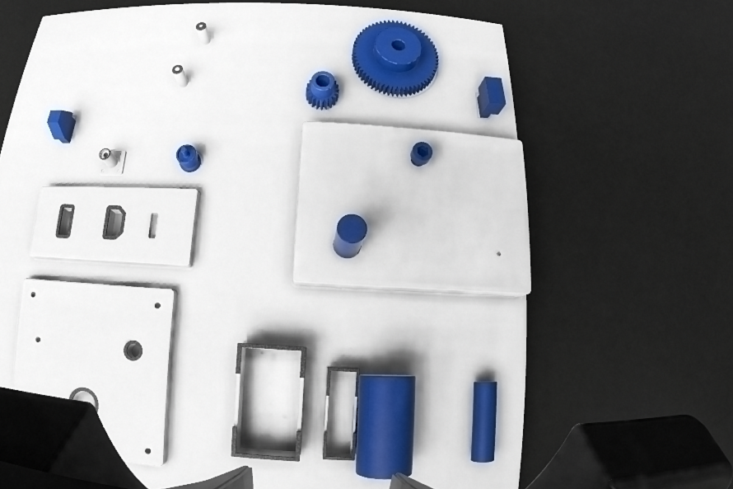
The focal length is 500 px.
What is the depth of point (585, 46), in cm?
35.5
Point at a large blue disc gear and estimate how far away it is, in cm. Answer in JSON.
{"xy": [403, 62], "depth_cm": 31.7}
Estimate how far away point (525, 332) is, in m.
0.302
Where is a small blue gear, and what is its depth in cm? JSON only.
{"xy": [322, 96], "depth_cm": 32.0}
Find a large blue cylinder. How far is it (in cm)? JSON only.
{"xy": [377, 442], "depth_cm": 25.9}
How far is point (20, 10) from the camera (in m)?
0.363
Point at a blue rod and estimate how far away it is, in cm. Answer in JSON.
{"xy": [355, 232], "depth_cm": 26.3}
